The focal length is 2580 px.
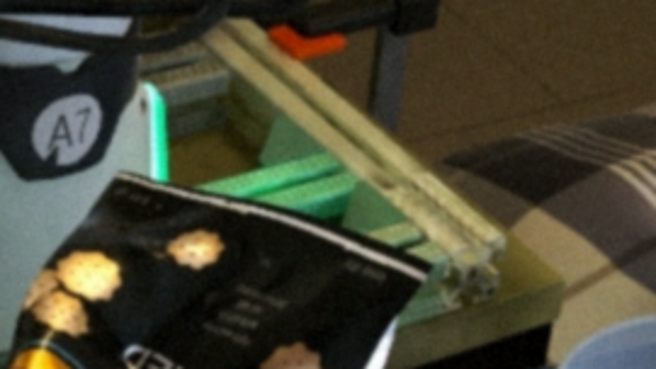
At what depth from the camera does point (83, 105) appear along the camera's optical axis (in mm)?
1126

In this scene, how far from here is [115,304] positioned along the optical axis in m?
0.703

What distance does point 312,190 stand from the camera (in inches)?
52.01

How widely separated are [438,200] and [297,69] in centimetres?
14.4

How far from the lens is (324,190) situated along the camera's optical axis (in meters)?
1.322

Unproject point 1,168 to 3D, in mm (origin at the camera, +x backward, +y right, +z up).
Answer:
(-1131, -143, 7)

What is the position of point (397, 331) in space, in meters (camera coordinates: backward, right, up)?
(-1.292, 0.035, -0.074)

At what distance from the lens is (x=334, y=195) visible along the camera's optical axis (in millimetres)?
1322

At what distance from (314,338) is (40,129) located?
0.458 m

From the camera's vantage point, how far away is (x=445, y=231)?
130.0 centimetres

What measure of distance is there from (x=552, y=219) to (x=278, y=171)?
0.270 metres

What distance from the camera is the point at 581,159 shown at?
1609 millimetres

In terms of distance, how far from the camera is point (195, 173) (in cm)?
139.7

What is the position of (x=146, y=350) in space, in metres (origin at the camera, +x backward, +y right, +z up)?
(-0.702, -0.049, -0.045)

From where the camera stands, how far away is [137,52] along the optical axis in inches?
21.36

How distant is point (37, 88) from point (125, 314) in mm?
418
